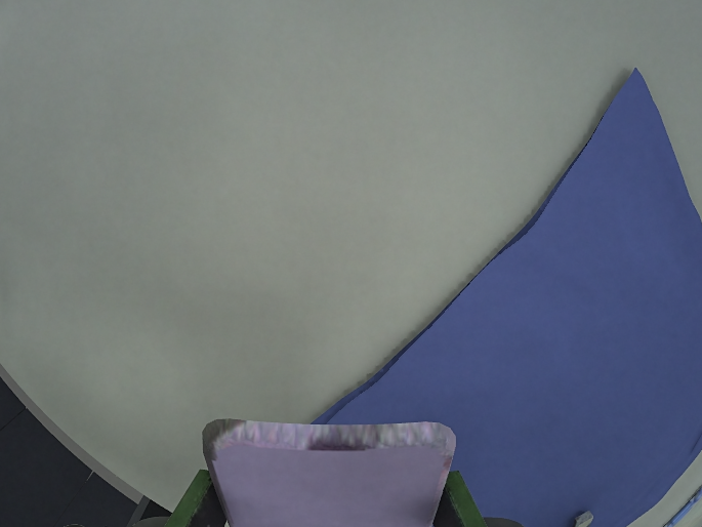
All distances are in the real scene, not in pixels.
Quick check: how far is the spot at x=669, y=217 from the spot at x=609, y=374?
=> 135 mm
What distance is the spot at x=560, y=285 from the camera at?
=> 184 mm
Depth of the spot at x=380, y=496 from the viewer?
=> 86 mm
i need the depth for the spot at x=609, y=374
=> 203 mm
